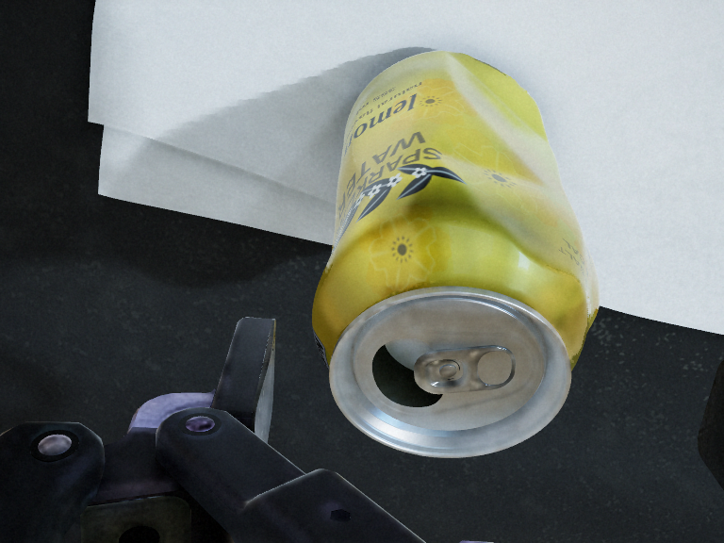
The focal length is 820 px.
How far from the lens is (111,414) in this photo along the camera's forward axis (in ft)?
1.105

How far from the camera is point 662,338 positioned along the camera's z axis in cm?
33.2

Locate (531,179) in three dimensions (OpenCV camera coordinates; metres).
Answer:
(0.043, -0.023, 0.208)

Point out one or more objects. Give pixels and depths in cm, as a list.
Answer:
- yellow soda can (438, 157): 19.4 cm

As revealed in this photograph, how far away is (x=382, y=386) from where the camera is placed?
0.654 feet

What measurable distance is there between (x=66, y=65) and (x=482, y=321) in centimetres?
17.3

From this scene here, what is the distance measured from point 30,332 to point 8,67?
0.107 m

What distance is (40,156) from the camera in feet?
0.945

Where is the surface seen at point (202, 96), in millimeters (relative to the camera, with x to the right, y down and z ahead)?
(-53, -58, 269)

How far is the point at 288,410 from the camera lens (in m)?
0.340

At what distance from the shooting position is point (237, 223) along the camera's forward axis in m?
0.304

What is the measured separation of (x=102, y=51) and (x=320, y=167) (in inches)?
3.16

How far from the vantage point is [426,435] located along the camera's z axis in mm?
201

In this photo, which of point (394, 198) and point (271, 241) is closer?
point (394, 198)

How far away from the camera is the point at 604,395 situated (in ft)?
1.136

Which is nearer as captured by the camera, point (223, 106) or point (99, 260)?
point (223, 106)

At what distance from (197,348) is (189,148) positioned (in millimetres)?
89

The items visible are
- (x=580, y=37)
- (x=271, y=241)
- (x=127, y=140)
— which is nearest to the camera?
(x=580, y=37)
